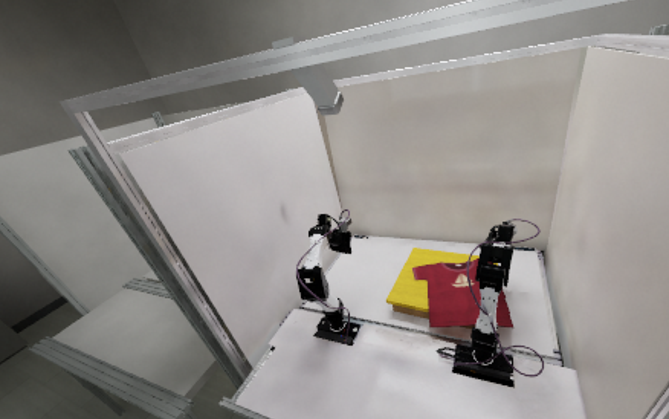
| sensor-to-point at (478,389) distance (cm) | 87.9 |
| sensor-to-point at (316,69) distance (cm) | 50.7 |
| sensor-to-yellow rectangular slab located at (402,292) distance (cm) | 126.7 |
